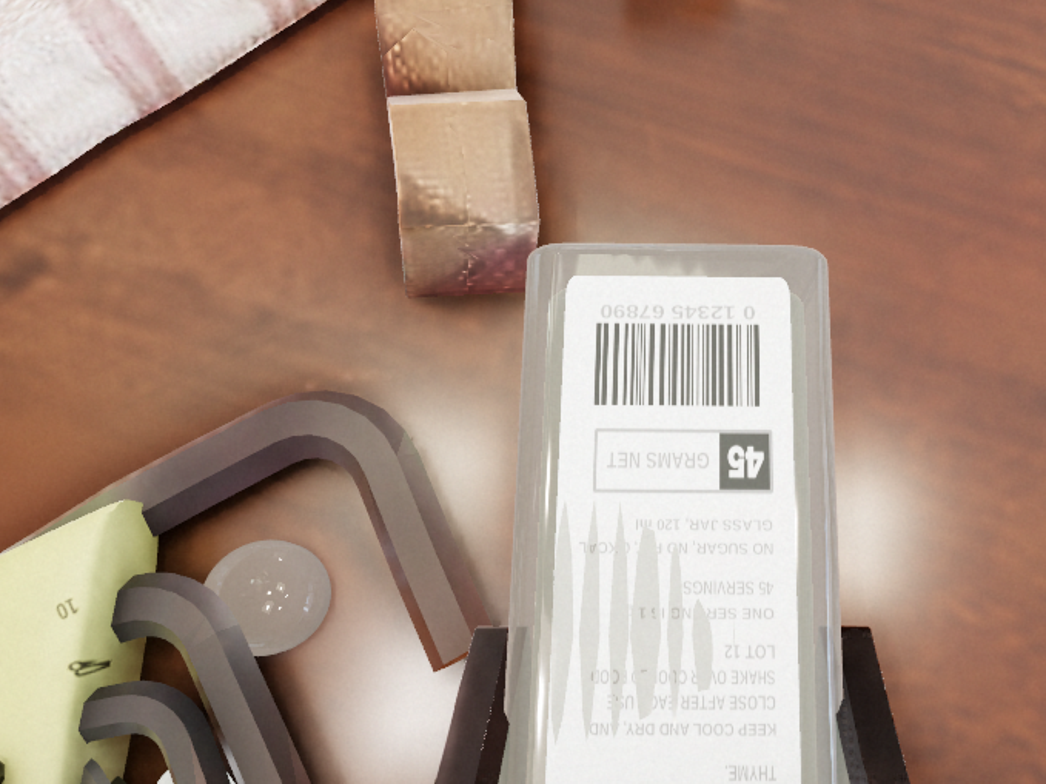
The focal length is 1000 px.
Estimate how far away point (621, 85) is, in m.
0.186
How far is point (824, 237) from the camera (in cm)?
17.8
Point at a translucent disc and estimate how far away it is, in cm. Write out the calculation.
Pixel: (278, 586)
Edge pixels: (243, 545), (307, 638)
Apparent size = √((307 − 243)² + (638 − 545)²) = 113 px
Actual size ≈ 1.8 cm
Distance from the camera = focal length × actual size / apparent size = 1000 × 1.8 / 113 = 15.9 cm
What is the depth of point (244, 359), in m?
0.171
